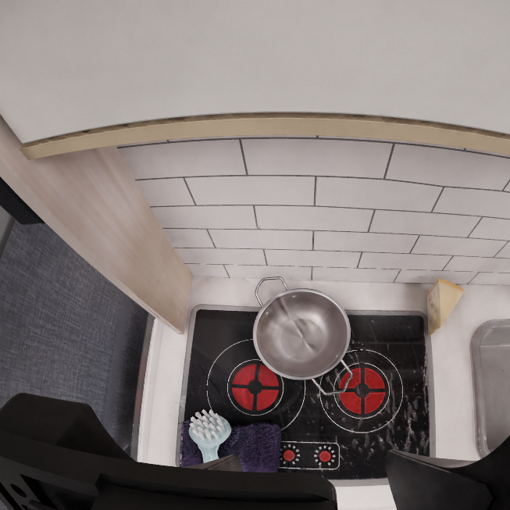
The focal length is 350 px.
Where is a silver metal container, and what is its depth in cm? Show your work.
Position in the image: (309, 323)
Edges: (284, 377), (321, 292)
Size in the image = sqrt((321 - 284)**2 + (377 - 292)**2) = 93 px
True size ~ 9.7 cm
Depth = focal length * true size / size in the image = 350 * 9.7 / 93 = 36.5 cm
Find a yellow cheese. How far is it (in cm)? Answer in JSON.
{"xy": [437, 313], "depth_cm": 35.6}
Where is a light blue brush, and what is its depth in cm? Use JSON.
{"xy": [213, 428], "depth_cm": 30.5}
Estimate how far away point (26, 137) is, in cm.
11.6
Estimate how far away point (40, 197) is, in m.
0.145
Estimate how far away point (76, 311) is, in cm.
34.1
